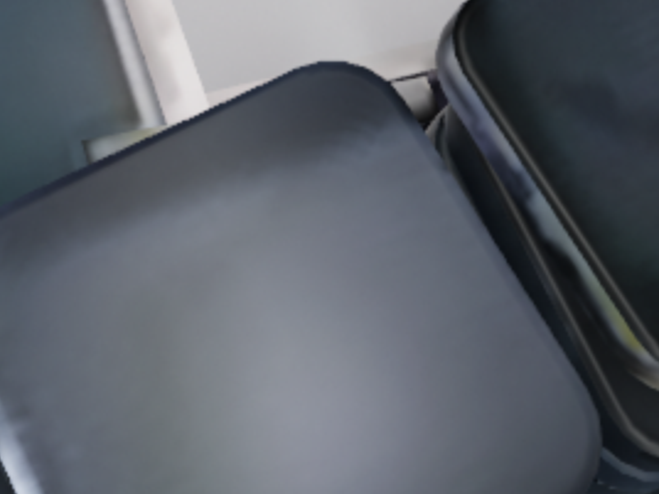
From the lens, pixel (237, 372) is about 0.220 meters away.
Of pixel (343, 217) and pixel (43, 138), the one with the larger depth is pixel (43, 138).
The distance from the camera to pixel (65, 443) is 0.211 meters.
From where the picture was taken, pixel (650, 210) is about 0.257 meters away.
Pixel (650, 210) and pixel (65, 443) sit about 0.149 meters from each other.
